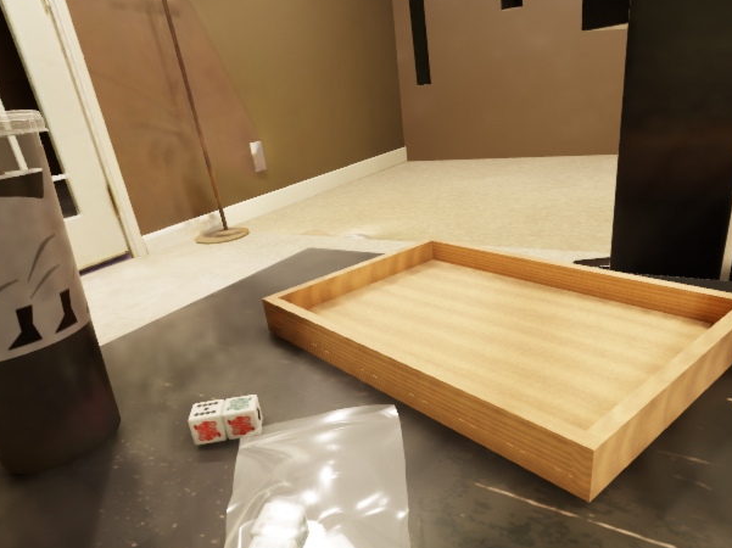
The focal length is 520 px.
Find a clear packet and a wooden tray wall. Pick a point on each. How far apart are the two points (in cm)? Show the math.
Clear packet: pixel (299, 523), depth ≈ 18.4 cm
Wooden tray wall: pixel (297, 296), depth ≈ 37.6 cm
Gap in the image plane ≈ 10.1 cm
Depth gap = 37.6 − 18.4 = 19.2 cm
Distance = √(gap in the image plane² + depth gap²) = √(10.1² + 19.2²) = 21.7 cm
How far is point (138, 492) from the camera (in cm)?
23.4
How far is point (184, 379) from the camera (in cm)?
32.6
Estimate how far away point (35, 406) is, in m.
0.240
